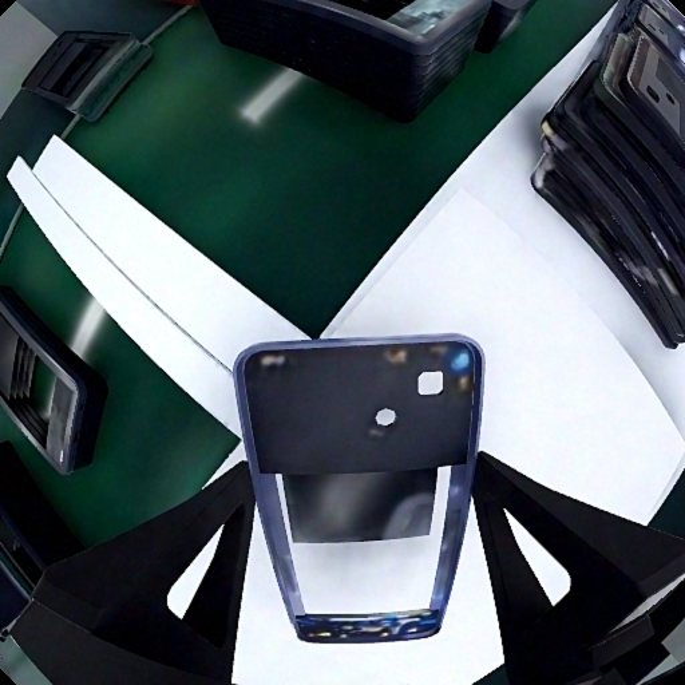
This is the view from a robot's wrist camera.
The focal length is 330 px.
**Gripper-to-dark frames at (68, 103) alignment offset, please. I need it in cm.**
left 22.3; up 20.0

**Hey, is the hand aimed at the white strip at (138, 315) to within about 5 centimeters?**
No

**How much further along its pointing direction must the tool tip go to reach the level of the white strip at (138, 315)? I need it in cm.**
7.4

